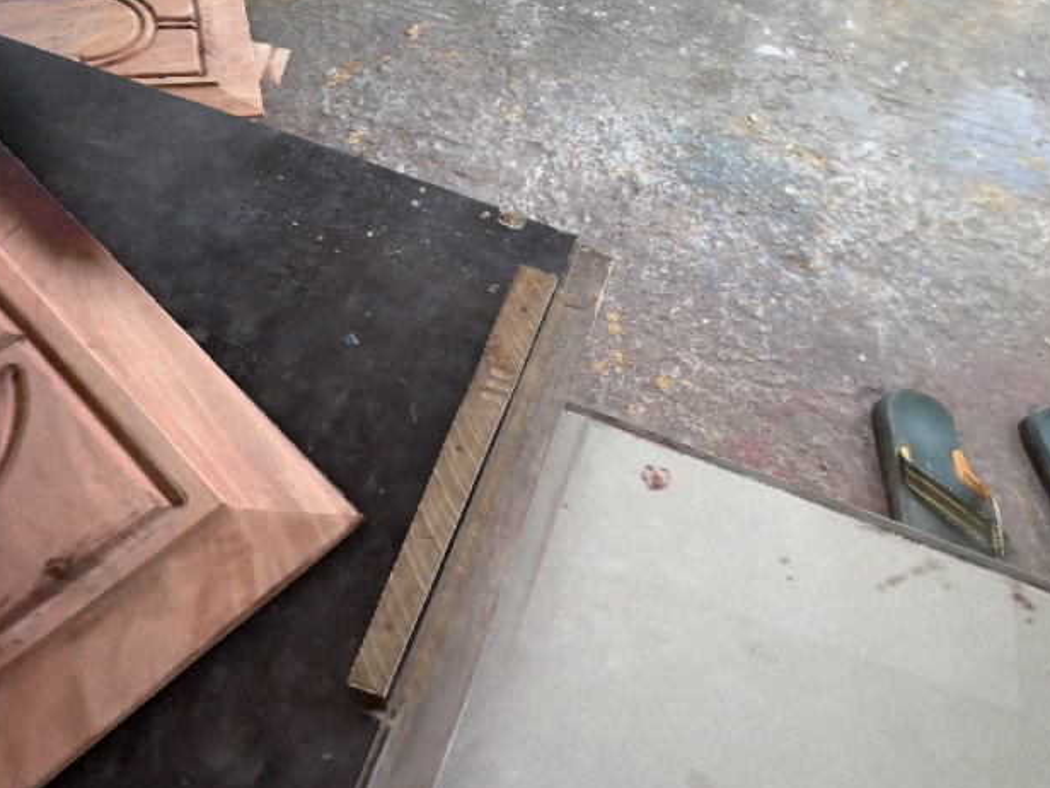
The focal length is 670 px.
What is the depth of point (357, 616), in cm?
30.5
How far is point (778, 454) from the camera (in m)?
0.650
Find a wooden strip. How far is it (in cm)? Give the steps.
Location: (473, 428)
Edge pixels: (364, 690), (540, 269)
Apparent size = sqrt((540 - 364)^2 + (690 - 269)^2) = 456 px
Physical size ≈ 24.1 cm
Distance = focal length * physical size / apparent size = 670 * 24.1 / 456 = 35.4 cm
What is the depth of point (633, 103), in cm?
90.2
